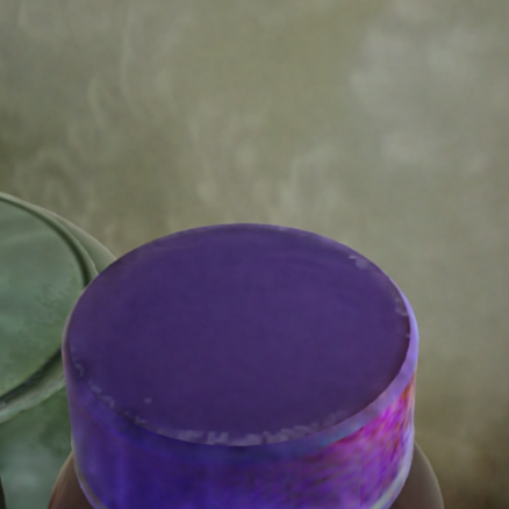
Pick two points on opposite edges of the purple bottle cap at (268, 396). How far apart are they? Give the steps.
Actual size ~ 4.3 cm
Endpoints: (67, 396), (414, 396)
Size in pixels = 414 - 67 = 347 px
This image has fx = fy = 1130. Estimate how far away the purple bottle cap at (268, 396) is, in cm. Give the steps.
Distance = focal length * actual size / size in pixels = 1130 * 4.3 / 347 = 14.0 cm
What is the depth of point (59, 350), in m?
0.258
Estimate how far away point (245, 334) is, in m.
0.146
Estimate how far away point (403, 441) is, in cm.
14.7
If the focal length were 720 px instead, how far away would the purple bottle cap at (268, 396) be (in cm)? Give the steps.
Distance = focal length * actual size / size in pixels = 720 * 4.3 / 347 = 8.9 cm
